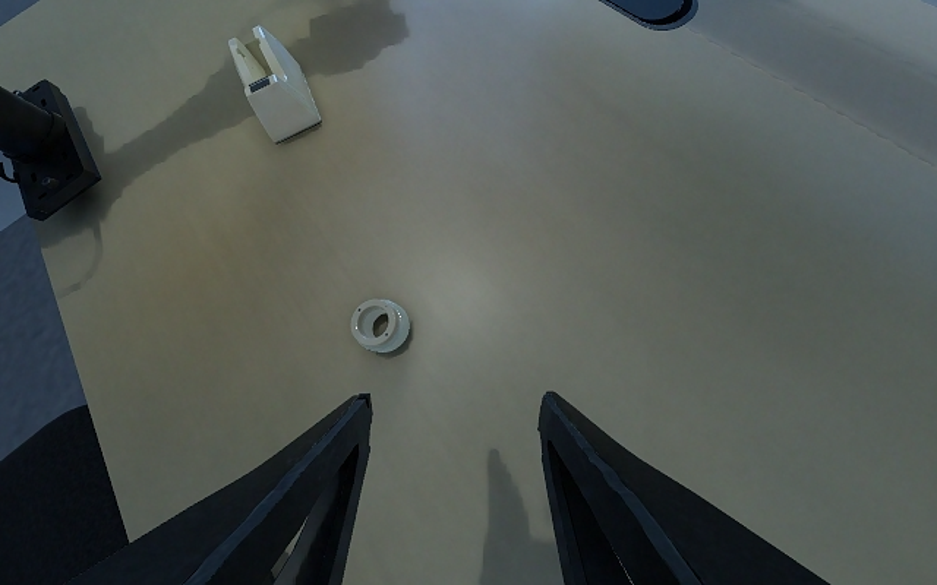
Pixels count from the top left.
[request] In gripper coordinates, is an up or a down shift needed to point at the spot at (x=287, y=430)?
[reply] down
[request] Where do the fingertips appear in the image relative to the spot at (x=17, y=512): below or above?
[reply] above
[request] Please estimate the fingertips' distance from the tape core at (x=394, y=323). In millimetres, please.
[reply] 151 mm
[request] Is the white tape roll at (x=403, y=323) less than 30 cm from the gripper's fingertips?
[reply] yes
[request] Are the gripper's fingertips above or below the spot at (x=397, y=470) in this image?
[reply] above
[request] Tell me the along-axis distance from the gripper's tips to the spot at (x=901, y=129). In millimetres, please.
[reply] 207 mm
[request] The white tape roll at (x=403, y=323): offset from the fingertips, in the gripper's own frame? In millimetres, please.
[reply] left 47 mm, then down 54 mm, then forward 141 mm
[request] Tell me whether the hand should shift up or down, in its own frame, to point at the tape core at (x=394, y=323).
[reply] down
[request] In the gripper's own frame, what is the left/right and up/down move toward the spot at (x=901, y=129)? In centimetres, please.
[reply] right 37.1 cm, then up 9.2 cm
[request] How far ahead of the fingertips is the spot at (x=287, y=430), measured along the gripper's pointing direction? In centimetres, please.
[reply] 11.0 cm
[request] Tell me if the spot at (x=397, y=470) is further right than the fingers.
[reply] no
